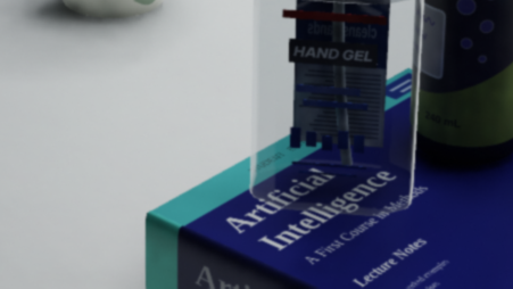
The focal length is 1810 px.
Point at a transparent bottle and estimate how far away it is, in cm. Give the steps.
Pixel: (327, 38)
Edge pixels: (251, 78), (418, 87)
Apparent size = √((418 - 251)² + (87 - 78)²) = 167 px
True size ≈ 6.7 cm
Distance = focal length · true size / apparent size = 1810 · 6.7 / 167 = 72.6 cm
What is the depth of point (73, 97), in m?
0.929
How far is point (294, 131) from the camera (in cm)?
72.8
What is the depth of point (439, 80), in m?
0.768
